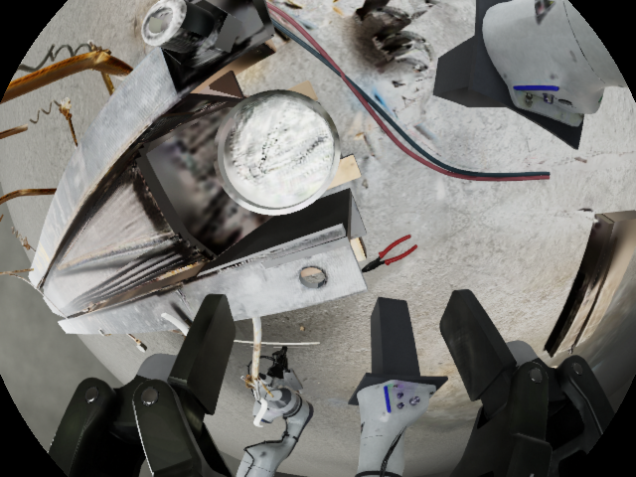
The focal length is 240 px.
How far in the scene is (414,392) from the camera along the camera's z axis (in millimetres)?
502

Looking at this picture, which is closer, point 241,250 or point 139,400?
point 139,400

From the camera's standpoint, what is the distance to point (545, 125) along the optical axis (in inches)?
7.95

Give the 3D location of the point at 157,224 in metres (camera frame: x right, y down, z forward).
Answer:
(-0.089, -0.008, 0.111)

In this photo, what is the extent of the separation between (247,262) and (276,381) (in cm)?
83.3

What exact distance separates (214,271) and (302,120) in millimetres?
105

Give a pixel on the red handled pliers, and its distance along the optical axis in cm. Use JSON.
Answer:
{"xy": [365, 269], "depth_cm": 78.0}

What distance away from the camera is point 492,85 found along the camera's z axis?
20.1cm

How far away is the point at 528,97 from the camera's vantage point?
0.608ft

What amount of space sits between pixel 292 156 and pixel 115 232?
13.1 cm

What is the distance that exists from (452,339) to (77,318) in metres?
0.527

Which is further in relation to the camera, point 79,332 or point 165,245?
point 79,332

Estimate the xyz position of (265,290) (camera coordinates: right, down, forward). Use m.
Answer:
(-0.030, 0.030, 0.134)

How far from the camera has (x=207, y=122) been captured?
12.8cm

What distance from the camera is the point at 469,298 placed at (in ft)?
0.230

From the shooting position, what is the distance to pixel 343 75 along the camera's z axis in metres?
0.509

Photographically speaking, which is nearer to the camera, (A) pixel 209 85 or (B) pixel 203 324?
(B) pixel 203 324

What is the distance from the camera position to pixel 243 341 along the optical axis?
3.612 feet
